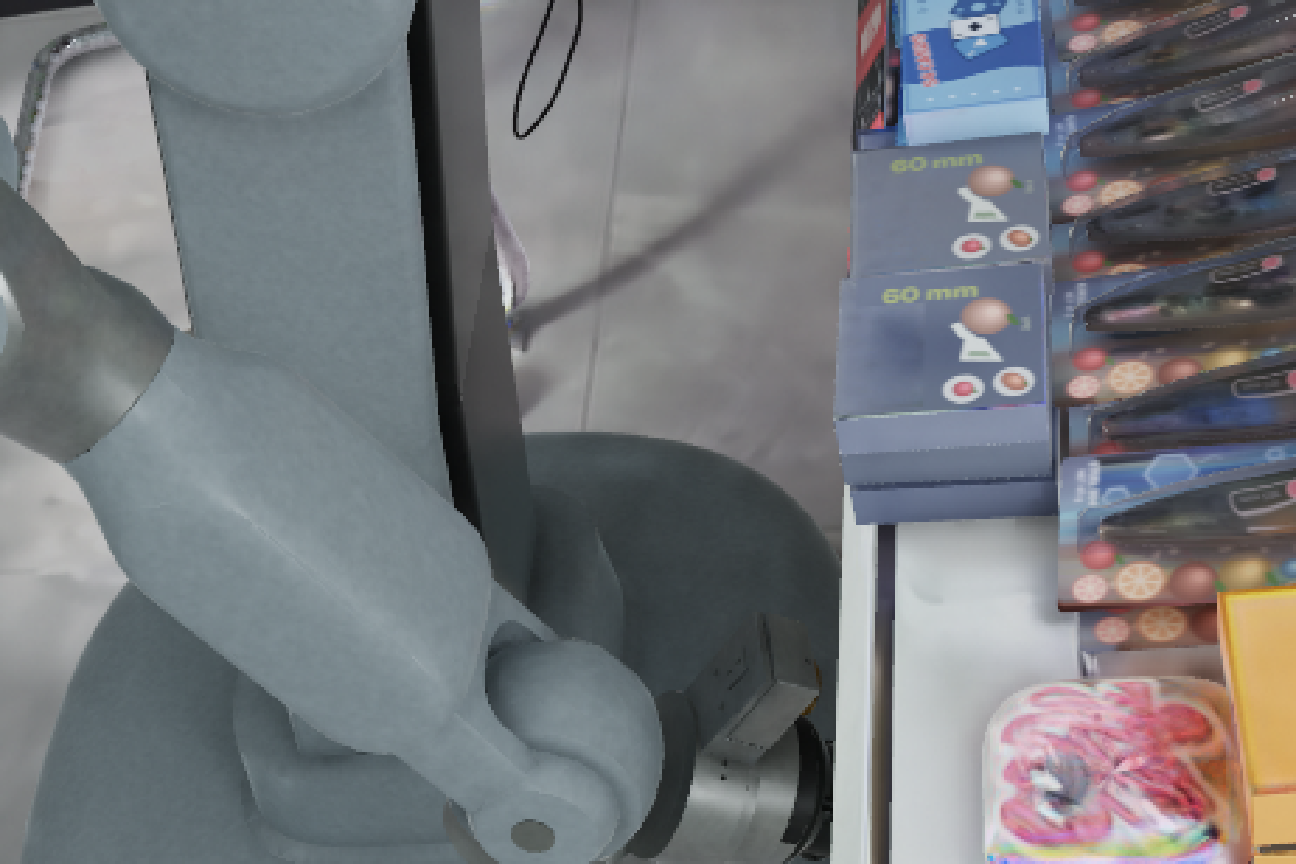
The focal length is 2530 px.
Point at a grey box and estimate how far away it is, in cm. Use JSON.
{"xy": [991, 217], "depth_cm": 102.2}
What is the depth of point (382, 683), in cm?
100.2
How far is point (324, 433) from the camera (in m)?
1.01
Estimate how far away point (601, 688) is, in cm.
105.7
